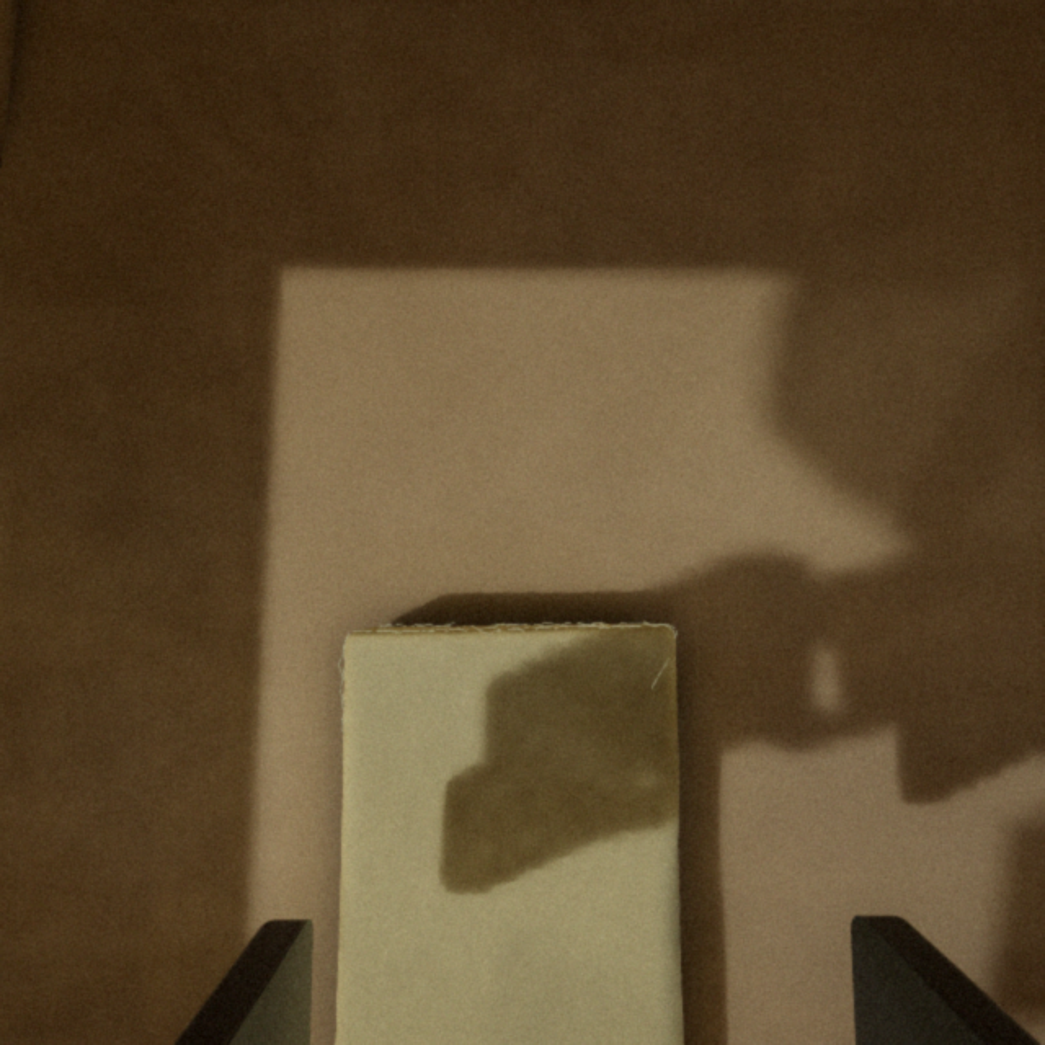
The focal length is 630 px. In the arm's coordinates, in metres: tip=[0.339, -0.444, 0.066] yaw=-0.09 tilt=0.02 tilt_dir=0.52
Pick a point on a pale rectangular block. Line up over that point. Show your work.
Pale rectangular block: pixel (459, 812)
Going straight down, the gripper lands at: (566, 890)
Offset right in the image: about -0.021 m
Offset up in the image: about 0.015 m
Image right, in the arm's axes = (cos(yaw), sin(yaw)) = (cos(-0.09), sin(-0.09)) = (0.996, -0.090)
Image up, in the arm's axes = (-sin(yaw), cos(yaw)) = (0.090, 0.996)
Move = offset right * image right + offset up * image up = -0.021 * (0.996, -0.090) + 0.015 * (0.090, 0.996) = (-0.020, 0.017) m
New position = tip + move = (0.339, -0.444) + (-0.020, 0.017) = (0.319, -0.427) m
Length of the move = sqrt((-0.020)^2 + 0.017^2) = 0.026 m
Lined up to begin with (within 0.02 m)? 0.026 >= 0.02, so no
